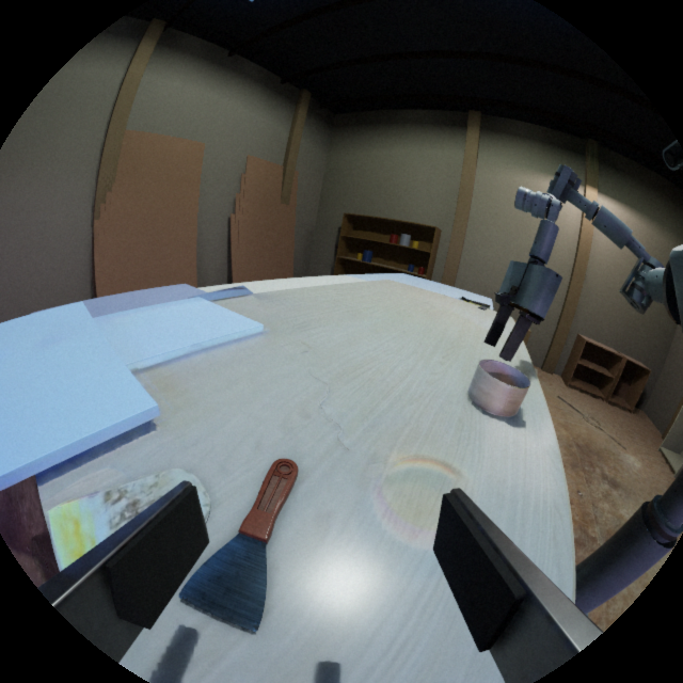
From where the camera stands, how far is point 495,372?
0.502 metres

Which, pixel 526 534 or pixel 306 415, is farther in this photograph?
pixel 306 415

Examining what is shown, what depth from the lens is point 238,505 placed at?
20.4 cm

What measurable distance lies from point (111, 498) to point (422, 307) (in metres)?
1.220

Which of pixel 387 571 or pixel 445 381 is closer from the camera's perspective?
pixel 387 571

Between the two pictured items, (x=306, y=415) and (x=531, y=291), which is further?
(x=531, y=291)

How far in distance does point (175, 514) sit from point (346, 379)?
0.408 metres

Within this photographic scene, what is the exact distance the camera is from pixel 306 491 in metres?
0.237

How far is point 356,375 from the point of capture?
48.7 centimetres

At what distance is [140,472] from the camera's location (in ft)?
0.649

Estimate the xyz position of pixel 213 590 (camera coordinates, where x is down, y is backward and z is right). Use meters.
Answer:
(0.177, -0.118, -0.091)

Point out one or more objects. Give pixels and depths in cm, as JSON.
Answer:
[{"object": "scraper", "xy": [242, 584], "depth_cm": 13.0}]

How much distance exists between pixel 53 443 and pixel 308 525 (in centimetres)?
27.1

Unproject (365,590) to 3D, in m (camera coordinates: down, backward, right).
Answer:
(0.193, -0.145, 0.019)

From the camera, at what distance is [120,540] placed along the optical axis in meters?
0.039

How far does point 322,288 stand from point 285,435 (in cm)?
95.7

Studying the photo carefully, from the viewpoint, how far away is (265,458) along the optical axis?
0.877ft

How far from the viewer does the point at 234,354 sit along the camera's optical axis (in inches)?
18.72
